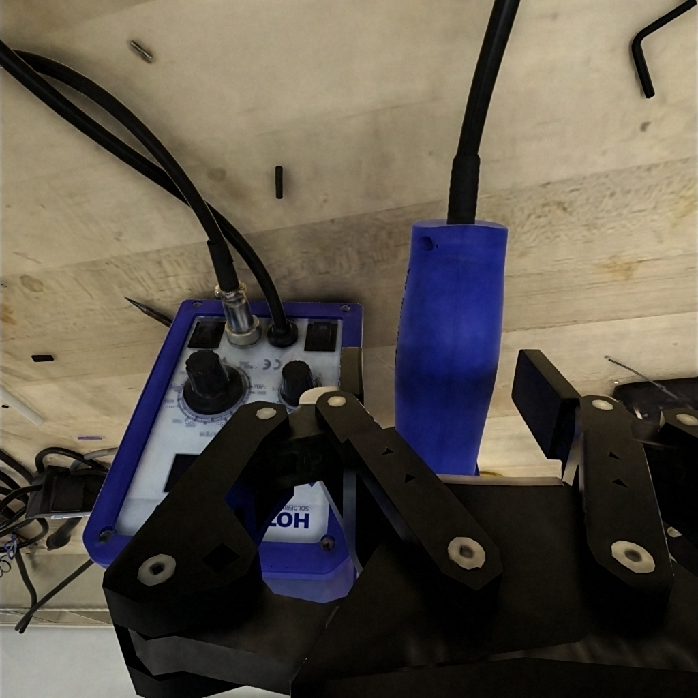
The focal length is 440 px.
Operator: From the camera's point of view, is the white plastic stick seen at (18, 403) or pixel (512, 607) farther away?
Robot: the white plastic stick seen at (18, 403)
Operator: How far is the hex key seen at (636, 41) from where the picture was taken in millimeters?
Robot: 146 mm
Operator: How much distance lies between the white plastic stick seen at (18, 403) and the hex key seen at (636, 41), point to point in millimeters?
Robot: 421 mm
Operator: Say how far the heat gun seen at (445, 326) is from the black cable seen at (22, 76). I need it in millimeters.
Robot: 164 mm
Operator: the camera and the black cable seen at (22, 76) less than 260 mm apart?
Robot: yes
